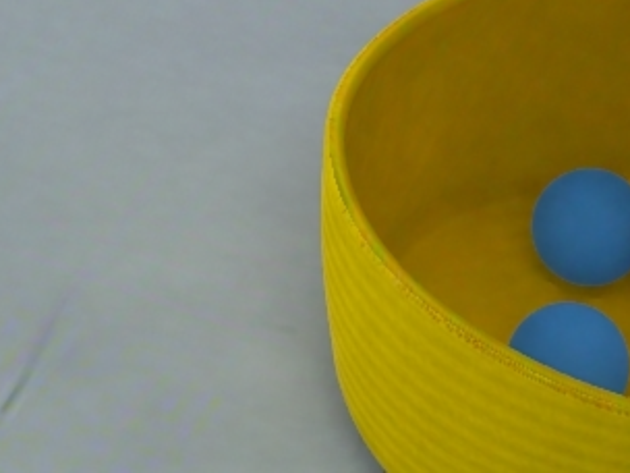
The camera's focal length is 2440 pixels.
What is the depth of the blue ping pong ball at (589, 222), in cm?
81.3
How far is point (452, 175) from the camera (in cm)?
84.1
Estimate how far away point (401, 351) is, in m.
0.707
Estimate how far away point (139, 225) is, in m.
0.844
